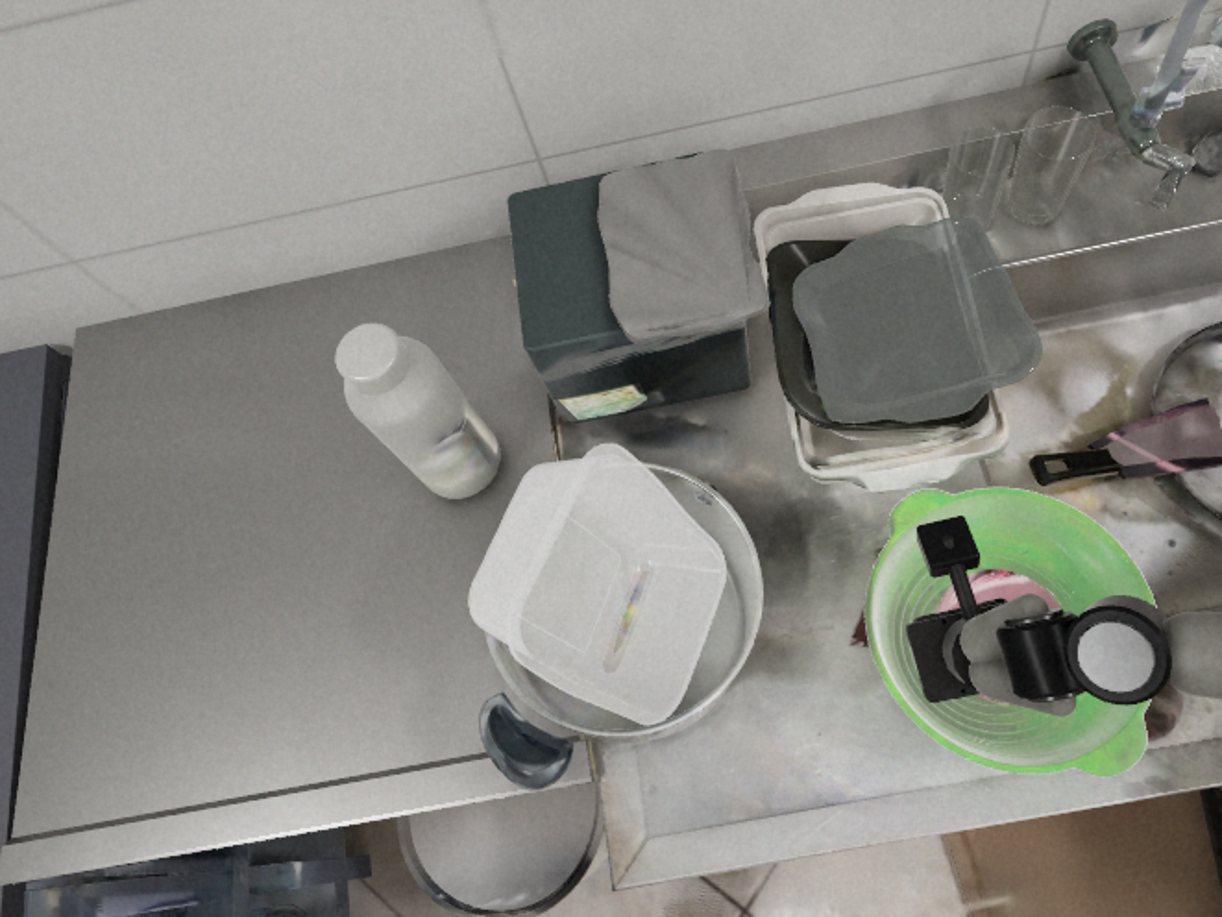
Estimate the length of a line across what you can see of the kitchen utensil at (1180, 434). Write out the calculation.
Real size ~ 7.8 cm
Edges: (1176, 407), (1186, 471)
Size in pixels = sqrt((1186 - 1176)**2 + (471 - 407)**2) = 65 px
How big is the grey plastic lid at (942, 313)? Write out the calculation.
Real size ~ 21.3 cm
Edges: (813, 360), (1014, 288)
Size in pixels = sqrt((1014 - 813)**2 + (360 - 288)**2) = 214 px
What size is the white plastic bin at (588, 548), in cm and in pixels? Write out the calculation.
Real size ~ 20.7 cm
Edges: (553, 685), (657, 479)
Size in pixels = sqrt((657 - 553)**2 + (685 - 479)**2) = 231 px
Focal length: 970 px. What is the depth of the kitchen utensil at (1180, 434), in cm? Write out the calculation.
Depth = focal length * real size / size in pixels = 970 * 7.8 / 65 = 116.4 cm
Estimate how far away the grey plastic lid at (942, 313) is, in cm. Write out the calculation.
Depth = focal length * real size / size in pixels = 970 * 21.3 / 214 = 96.5 cm
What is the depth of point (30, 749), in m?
1.044
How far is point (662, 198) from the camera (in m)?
0.992
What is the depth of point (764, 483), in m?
1.066
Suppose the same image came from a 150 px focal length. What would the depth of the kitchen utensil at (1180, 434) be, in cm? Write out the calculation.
Depth = focal length * real size / size in pixels = 150 * 7.8 / 65 = 18.0 cm
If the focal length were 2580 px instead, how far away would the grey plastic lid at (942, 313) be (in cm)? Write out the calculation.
Depth = focal length * real size / size in pixels = 2580 * 21.3 / 214 = 256.8 cm
